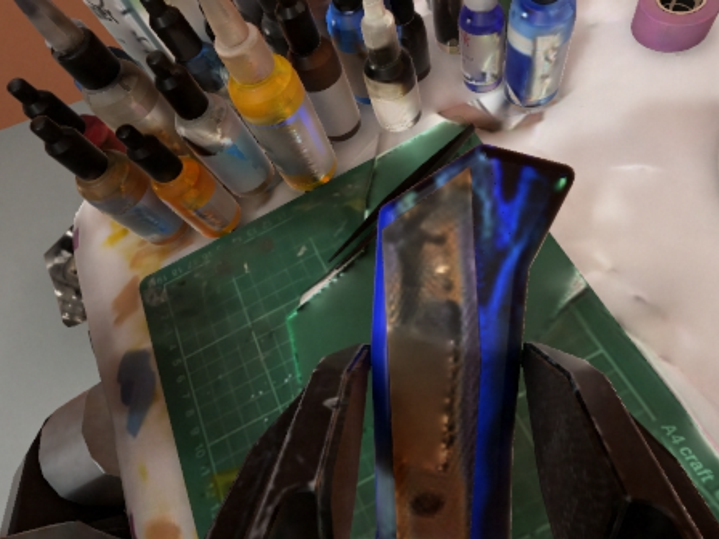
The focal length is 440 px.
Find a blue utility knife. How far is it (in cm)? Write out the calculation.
Pixel: (479, 215)
Edges: (371, 351), (519, 375)
Span in pixels = √((519 − 371)² + (375 − 351)²) = 150 px
True span ≈ 3.4 cm
Distance = focal length × true span ÷ span in pixels = 440 × 3.4 ÷ 150 = 10.0 cm
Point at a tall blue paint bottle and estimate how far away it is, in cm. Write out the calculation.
Pixel: (535, 48)
Edges: (533, 107), (543, 4)
Span in pixels = √((543 − 533)² + (107 − 4)²) = 103 px
True span ≈ 5.6 cm
Distance = focal length × true span ÷ span in pixels = 440 × 5.6 ÷ 103 = 23.9 cm
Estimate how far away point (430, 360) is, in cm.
9.5
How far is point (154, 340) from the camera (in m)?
0.24
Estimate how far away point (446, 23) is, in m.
0.27
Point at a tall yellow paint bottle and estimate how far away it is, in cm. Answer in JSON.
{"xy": [265, 116], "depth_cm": 21.1}
